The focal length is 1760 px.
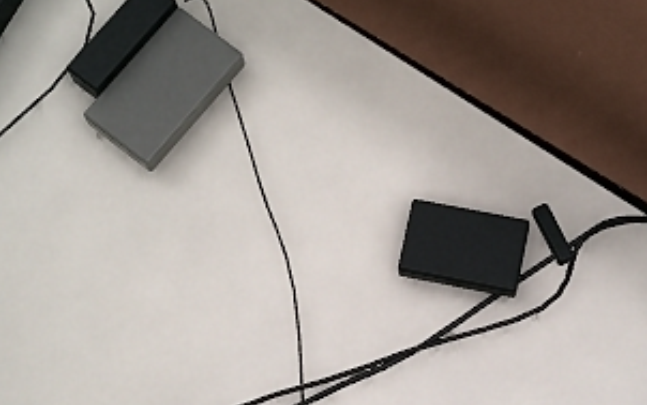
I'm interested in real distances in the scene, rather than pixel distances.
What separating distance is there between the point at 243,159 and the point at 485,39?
0.219 m

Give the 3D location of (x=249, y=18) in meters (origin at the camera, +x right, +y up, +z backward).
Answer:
(-0.061, 0.152, -1.456)

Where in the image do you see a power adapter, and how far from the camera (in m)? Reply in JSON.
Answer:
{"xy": [470, 251], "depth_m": 1.359}

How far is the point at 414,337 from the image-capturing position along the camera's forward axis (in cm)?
136.1

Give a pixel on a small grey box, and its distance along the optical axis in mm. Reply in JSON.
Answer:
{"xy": [170, 99], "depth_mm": 1413}

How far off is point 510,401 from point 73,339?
1.126 feet

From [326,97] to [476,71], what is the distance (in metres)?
0.123

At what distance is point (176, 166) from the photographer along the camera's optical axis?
1419 mm

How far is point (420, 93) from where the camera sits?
1424 millimetres

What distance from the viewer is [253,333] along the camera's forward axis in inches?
53.96

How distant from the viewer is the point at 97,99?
1.417 metres

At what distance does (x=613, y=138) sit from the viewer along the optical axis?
1394 mm

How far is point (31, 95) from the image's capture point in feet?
4.749

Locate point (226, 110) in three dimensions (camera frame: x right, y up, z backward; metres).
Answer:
(-0.079, 0.075, -1.431)

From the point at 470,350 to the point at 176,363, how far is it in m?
0.228

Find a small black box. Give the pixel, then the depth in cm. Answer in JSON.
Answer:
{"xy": [112, 37], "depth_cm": 142.3}

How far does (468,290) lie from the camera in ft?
4.493
